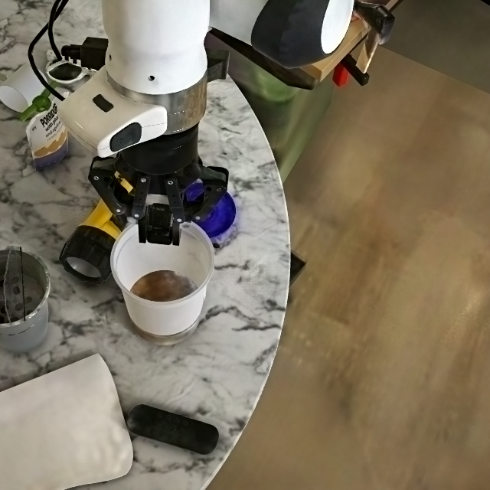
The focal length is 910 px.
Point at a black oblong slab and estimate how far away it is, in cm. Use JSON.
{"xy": [161, 429], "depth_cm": 104.2}
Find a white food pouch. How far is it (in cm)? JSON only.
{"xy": [45, 131], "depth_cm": 115.2}
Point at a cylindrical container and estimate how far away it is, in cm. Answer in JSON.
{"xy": [25, 275], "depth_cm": 100.4}
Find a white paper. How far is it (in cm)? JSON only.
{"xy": [40, 439], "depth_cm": 103.6}
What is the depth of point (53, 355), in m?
1.09
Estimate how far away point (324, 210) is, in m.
2.08
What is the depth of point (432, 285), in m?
2.01
